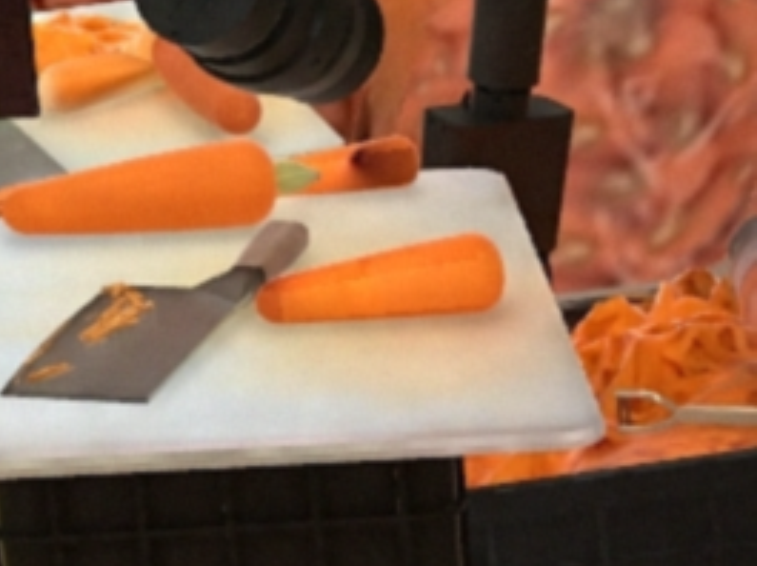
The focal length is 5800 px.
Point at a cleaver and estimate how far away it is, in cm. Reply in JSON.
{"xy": [95, 350], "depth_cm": 323.7}
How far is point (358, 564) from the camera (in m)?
3.183
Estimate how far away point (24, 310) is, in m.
3.339
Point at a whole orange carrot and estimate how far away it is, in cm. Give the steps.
Position in the image: (141, 204)
Opposite edges: (3, 222), (316, 169)
Apparent span = √((316 − 3)² + (222 − 169)²) = 317 px
True span ≈ 19.1 cm
Distance = focal length × true span ÷ apparent span = 5800 × 19.1 ÷ 317 = 349.5 cm
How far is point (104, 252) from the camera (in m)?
3.450
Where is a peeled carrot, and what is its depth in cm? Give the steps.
Position in the image: (441, 278)
Opposite edges: (260, 315), (502, 266)
Apparent span = √((502 − 260)² + (315 − 266)²) = 247 px
True span ≈ 13.9 cm
Distance = focal length × true span ÷ apparent span = 5800 × 13.9 ÷ 247 = 326.4 cm
